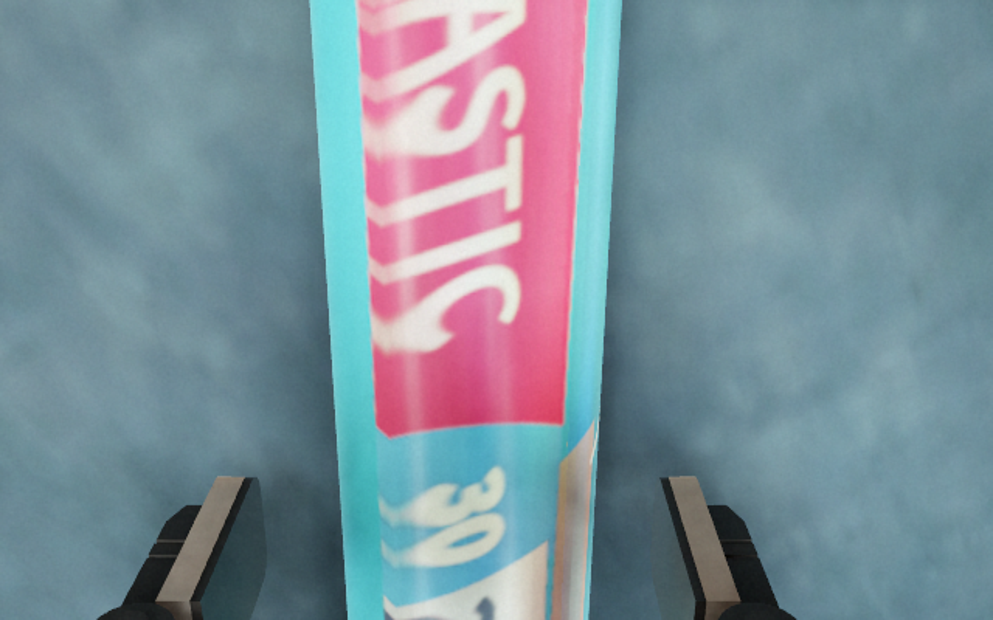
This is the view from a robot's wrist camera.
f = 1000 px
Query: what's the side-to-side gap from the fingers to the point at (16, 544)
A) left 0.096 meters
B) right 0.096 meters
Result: A) left 0.096 meters
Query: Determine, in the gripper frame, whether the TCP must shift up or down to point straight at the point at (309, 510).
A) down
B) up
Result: A) down
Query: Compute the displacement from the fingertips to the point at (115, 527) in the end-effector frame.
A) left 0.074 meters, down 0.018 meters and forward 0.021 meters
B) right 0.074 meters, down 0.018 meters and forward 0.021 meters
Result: A) left 0.074 meters, down 0.018 meters and forward 0.021 meters
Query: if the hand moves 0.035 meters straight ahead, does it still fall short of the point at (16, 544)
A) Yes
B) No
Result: B) No
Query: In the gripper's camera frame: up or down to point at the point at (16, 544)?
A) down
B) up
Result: A) down
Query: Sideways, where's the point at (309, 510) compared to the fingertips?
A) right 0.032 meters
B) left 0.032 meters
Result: B) left 0.032 meters
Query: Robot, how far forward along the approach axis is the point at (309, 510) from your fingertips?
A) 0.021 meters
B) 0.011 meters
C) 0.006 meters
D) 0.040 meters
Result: A) 0.021 meters
